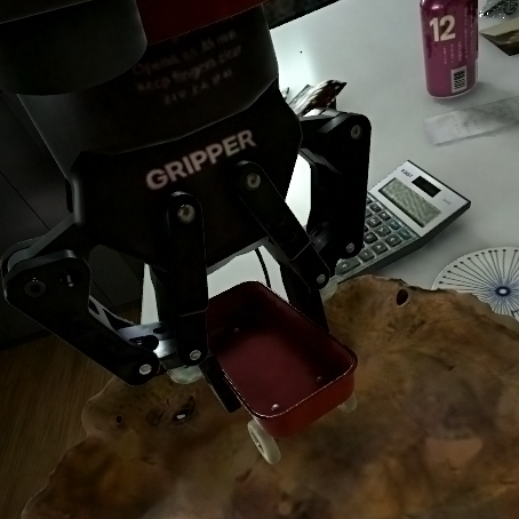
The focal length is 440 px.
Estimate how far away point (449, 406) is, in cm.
25.1
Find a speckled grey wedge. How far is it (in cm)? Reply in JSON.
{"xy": [514, 1], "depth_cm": 71.2}
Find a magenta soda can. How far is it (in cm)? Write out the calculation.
Pixel: (438, 16)
Endpoints: (421, 40), (477, 39)
Size in pixels = √((477 - 421)² + (40 - 39)²) = 56 px
Physical size ≈ 6.5 cm
Depth = focal length × physical size / size in pixels = 440 × 6.5 / 56 = 51.1 cm
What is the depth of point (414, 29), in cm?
79.6
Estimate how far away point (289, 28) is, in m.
1.063
